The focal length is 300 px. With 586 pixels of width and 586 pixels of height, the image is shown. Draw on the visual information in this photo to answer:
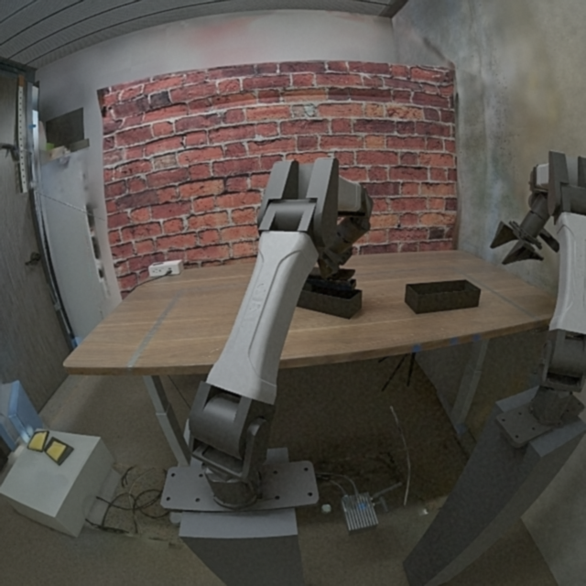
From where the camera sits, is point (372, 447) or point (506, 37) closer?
point (506, 37)

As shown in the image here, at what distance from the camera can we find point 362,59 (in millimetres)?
1562

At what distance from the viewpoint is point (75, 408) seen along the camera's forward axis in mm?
1560

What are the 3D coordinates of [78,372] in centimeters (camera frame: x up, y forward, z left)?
(-19.1, 58.5, 51.7)

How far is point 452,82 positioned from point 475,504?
1625mm

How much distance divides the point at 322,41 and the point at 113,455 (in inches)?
109.22

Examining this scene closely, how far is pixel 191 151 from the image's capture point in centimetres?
108.7

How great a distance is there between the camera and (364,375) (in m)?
1.865

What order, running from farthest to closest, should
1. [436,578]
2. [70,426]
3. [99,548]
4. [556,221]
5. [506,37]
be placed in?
[70,426] > [99,548] > [506,37] > [436,578] > [556,221]

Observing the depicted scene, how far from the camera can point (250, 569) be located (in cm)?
31.3

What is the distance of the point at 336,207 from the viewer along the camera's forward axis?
39.4cm

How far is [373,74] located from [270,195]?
1.086 m

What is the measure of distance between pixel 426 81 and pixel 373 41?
88.7 cm

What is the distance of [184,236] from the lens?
1.215m

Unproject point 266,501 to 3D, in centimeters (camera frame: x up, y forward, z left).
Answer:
(-25.1, 30.4, 3.1)

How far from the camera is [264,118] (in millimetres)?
1068

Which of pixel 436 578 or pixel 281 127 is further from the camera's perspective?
pixel 281 127
